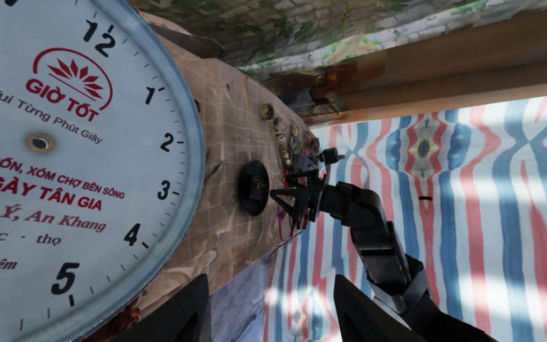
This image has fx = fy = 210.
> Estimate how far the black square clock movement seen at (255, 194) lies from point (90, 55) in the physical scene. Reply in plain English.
The distance is about 34.9 centimetres.
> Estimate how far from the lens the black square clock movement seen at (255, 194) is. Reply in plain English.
Looks like 46.6 centimetres.
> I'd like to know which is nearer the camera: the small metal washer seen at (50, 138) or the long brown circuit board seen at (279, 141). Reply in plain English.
The small metal washer, by the look of it.
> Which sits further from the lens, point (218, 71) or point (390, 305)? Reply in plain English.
Point (390, 305) lies farther out.
